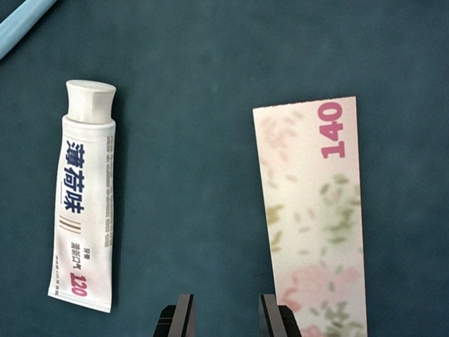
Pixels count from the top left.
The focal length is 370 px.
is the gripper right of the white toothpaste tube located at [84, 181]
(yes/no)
Yes
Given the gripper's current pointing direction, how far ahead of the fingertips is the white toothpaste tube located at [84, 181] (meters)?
Around 0.088 meters forward.
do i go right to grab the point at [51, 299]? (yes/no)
No
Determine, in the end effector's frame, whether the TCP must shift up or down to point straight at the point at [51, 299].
For pointing at the point at [51, 299], the required vertical shift in gripper coordinates is down.
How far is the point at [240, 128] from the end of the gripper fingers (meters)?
0.131 meters, roughly.
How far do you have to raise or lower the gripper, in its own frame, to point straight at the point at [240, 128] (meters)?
In the gripper frame, the vertical correction needed to align with the point at [240, 128] is 0.082 meters up.
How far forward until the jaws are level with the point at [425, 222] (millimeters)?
Around 92 millimeters forward.
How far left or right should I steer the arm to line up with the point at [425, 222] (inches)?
5.5 inches right to line up with the point at [425, 222].
